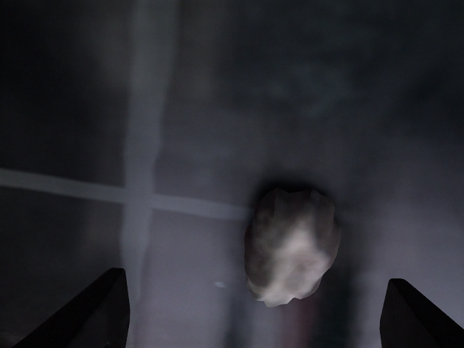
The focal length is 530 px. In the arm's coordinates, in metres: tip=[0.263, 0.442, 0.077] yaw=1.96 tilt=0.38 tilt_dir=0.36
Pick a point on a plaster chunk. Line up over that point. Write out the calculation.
Plaster chunk: pixel (282, 223)
Where the gripper would land: (259, 171)
Offset right in the image ≈ 0.007 m
Offset up in the image ≈ -0.009 m
Image right, in the arm's axes = (cos(yaw), sin(yaw)) = (cos(1.96), sin(1.96)) = (-0.379, 0.925)
Image up, in the arm's axes = (-sin(yaw), cos(yaw)) = (-0.925, -0.379)
Move = offset right × image right + offset up × image up = 0.007 × (-0.379, 0.925) + (-0.009) × (-0.925, -0.379) = (0.006, 0.010) m
New position = tip + move = (0.263, 0.442) + (0.006, 0.010) = (0.269, 0.452) m
Length of the move = √(0.006² + 0.010²) = 0.012 m
Lined up to begin with (within 0.02 m)? 0.012 < 0.02, so yes
